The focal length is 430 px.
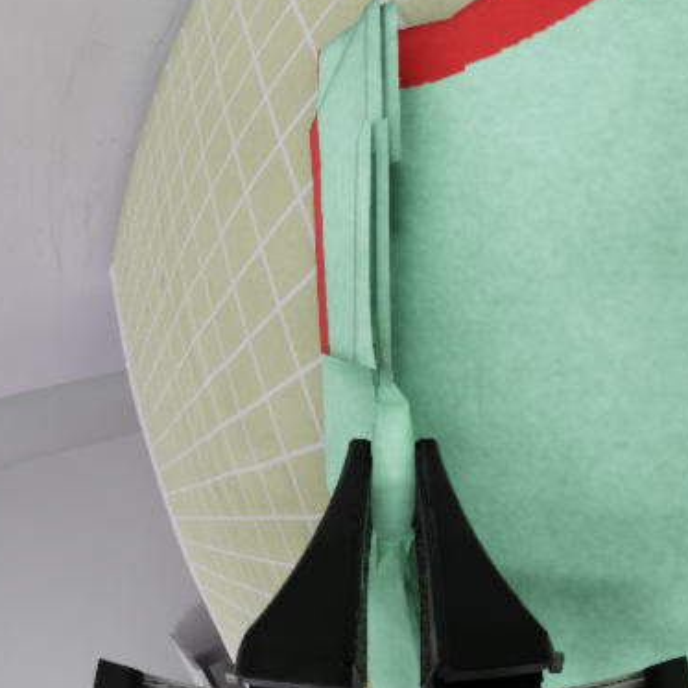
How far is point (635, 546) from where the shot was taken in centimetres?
9.0

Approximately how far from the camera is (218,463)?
360 mm

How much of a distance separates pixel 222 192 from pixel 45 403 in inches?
52.92

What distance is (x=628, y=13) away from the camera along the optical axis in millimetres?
71

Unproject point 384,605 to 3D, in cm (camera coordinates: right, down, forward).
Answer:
(1.6, 11.4, 16.2)

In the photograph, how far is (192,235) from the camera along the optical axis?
331 mm

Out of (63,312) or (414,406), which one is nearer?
(414,406)

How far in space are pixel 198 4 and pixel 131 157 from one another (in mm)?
241

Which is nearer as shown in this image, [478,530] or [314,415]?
[478,530]

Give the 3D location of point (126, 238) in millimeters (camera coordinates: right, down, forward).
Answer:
(-324, -160, 572)

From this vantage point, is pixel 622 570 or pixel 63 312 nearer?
pixel 622 570

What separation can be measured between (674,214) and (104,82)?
1.672 ft

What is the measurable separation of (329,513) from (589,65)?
13.6cm

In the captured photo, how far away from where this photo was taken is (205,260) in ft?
1.02

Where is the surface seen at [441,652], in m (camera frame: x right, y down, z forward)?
(0.017, 0.055, 0.061)

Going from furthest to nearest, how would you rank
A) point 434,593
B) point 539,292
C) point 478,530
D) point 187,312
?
point 187,312, point 478,530, point 539,292, point 434,593

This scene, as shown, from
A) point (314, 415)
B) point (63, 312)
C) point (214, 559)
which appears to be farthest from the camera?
point (63, 312)

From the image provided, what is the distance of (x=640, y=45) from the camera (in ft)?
0.24

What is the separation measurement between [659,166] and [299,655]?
131 millimetres

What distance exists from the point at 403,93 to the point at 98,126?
1.486ft

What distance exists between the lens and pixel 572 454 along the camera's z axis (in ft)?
0.35

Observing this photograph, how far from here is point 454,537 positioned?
3.49 inches

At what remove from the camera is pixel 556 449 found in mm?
110
